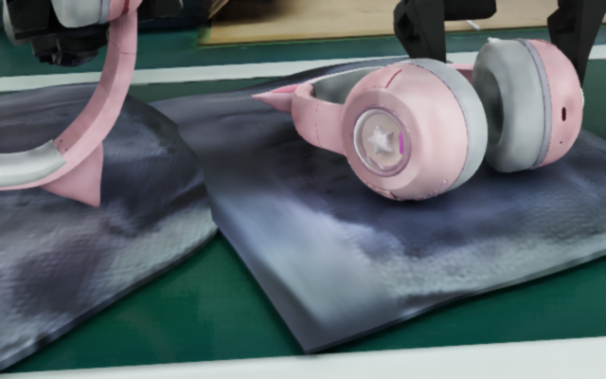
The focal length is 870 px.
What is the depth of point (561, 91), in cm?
54.2
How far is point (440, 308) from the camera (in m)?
0.462
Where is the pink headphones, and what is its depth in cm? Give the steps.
Position in the image: (466, 120)
Opposite edges: (323, 147), (583, 95)
Apparent span = √((583 − 323)² + (147 − 95)²) = 265 px
Real span ≈ 16.9 cm
Depth = focal length × real span / apparent span = 870 × 16.9 / 265 = 55.5 cm
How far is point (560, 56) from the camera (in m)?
0.555
